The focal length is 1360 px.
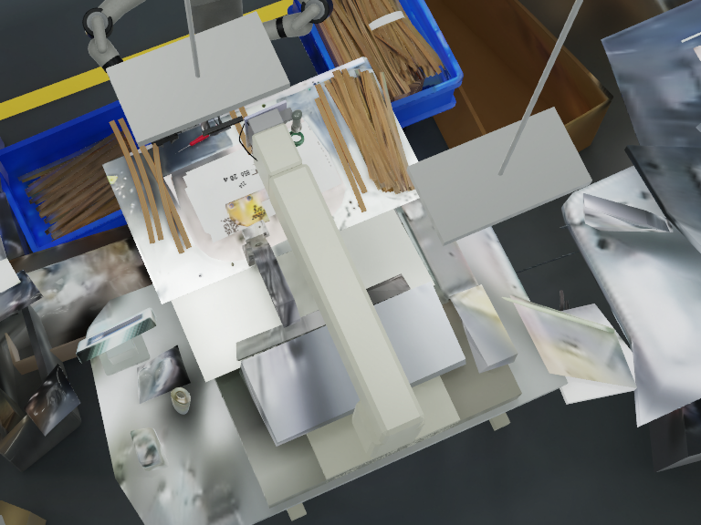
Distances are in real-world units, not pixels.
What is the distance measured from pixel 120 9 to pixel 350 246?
3.346ft

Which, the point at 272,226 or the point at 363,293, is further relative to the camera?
the point at 272,226

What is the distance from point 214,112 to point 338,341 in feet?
3.24

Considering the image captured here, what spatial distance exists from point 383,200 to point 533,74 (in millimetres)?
1323

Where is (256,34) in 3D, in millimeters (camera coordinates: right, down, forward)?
(-223, -539, 3210)

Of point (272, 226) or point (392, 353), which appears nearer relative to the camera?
point (392, 353)

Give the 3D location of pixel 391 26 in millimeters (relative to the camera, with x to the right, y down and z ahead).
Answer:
(145, -844, 4872)

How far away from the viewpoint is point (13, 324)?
4804 millimetres

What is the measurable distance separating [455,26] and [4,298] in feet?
7.19

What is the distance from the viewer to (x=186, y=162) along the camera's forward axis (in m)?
4.38

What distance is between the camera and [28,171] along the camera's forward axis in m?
5.32

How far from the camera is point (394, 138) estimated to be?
14.516 ft

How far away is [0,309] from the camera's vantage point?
14.718 ft

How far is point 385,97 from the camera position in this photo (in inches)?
175.86

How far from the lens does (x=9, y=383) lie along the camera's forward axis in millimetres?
4947

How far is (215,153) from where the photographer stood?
4396 millimetres

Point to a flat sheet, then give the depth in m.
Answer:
(231, 221), 4.334 m

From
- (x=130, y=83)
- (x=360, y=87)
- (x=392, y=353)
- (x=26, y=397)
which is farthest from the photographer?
(x=26, y=397)
